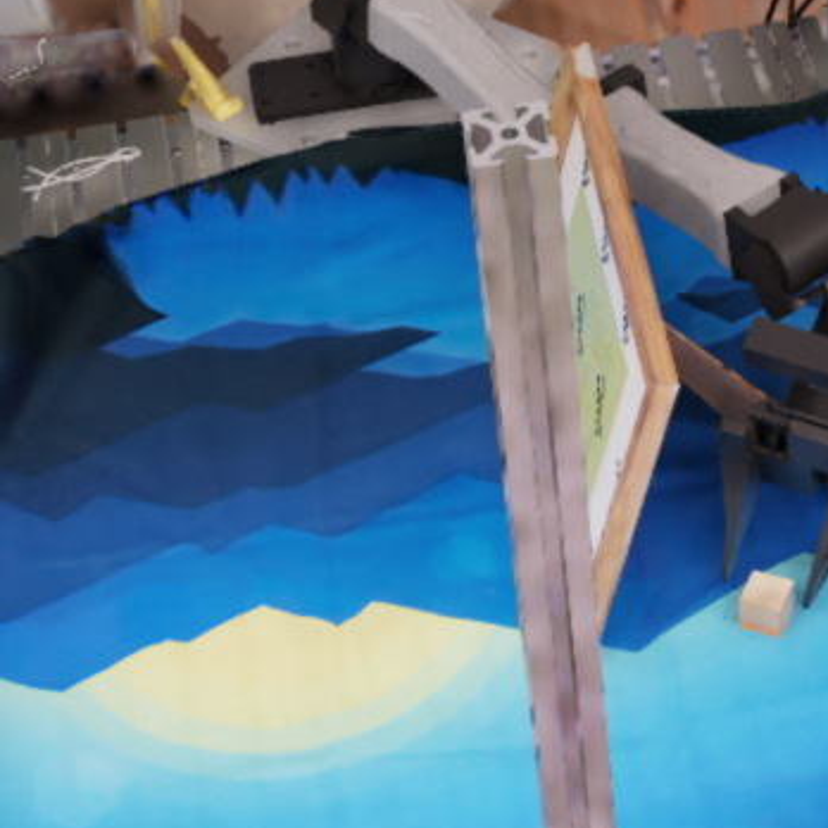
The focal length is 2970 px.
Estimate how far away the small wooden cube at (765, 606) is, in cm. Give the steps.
Actual size ≈ 3.9 cm
Endpoints: (759, 632), (773, 576)
Apparent size = √((773 − 759)² + (632 − 576)²) = 58 px
Distance = focal length × actual size / apparent size = 2970 × 3.9 / 58 = 199.7 cm
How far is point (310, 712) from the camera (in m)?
1.977
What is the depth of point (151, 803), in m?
1.925
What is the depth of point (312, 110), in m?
2.385
